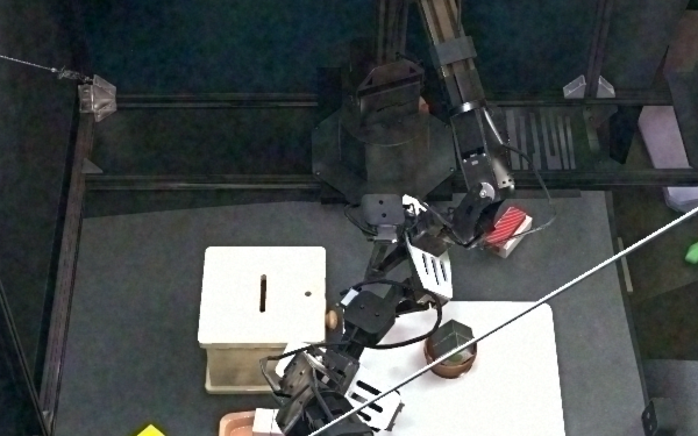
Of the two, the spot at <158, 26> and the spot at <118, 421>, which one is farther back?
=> That would be the spot at <158, 26>.
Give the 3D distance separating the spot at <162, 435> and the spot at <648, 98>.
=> 0.91 m or so.
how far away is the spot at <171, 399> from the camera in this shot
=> About 1.64 m from the camera.
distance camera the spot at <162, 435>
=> Maybe 1.56 m.
